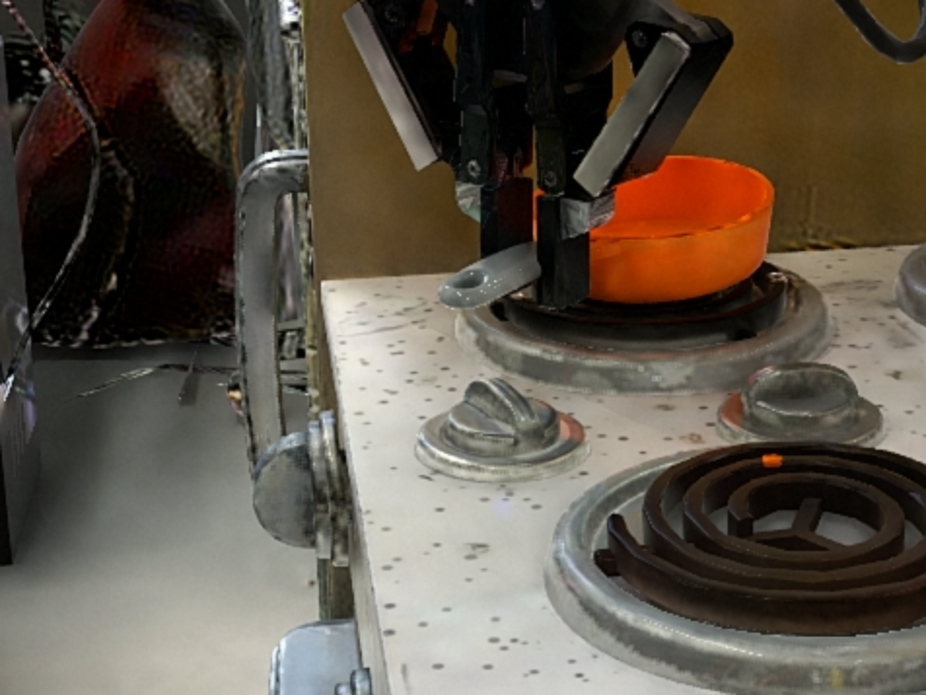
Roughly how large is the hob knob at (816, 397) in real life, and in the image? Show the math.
Actual span ~ 3.7 cm
Opposite edges: (741, 397), (857, 397)
Apparent span = 857 - 741 = 116 px
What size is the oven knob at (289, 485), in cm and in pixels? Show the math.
Actual span ~ 4.1 cm
Opposite edges: (286, 436), (293, 546)
Apparent span = sqrt((293 - 286)**2 + (546 - 436)**2) = 110 px
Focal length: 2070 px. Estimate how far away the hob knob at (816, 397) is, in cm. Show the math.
Depth = focal length * actual span / apparent span = 2070 * 3.7 / 116 = 66.0 cm
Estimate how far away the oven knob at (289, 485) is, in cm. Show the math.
Depth = focal length * actual span / apparent span = 2070 * 4.1 / 110 = 77.2 cm
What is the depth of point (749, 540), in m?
0.550
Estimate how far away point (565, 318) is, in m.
0.705
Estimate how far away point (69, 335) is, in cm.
234.2
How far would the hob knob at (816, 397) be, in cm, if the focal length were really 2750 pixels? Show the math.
Depth = focal length * actual span / apparent span = 2750 * 3.7 / 116 = 87.7 cm
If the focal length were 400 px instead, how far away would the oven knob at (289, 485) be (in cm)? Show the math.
Depth = focal length * actual span / apparent span = 400 * 4.1 / 110 = 14.9 cm
